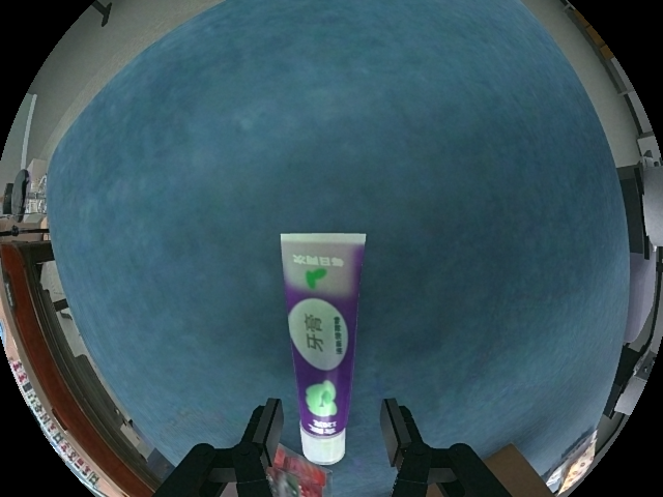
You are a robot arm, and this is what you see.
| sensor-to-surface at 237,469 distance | 2.3 inches |
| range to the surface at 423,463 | 2.5 inches |
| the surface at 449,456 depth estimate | 2.5 inches |
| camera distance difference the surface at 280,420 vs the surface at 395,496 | 2.4 inches |
